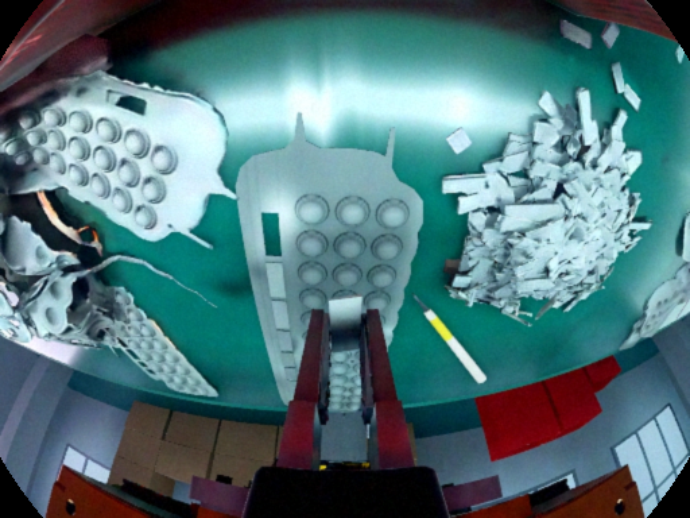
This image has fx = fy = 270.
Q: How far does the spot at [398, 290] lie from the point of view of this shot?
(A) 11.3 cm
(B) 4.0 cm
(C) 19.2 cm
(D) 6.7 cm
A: C
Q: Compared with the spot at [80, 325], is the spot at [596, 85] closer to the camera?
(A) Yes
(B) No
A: A
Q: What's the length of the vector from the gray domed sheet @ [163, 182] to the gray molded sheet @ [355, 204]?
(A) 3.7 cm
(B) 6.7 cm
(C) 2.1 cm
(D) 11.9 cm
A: D
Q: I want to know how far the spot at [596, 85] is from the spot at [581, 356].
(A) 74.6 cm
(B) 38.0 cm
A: B
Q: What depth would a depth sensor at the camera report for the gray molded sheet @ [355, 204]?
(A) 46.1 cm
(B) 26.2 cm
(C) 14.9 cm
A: C
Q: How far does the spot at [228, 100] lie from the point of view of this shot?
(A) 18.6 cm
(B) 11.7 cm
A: B
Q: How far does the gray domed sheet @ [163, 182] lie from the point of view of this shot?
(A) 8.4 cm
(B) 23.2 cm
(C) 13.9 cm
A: C
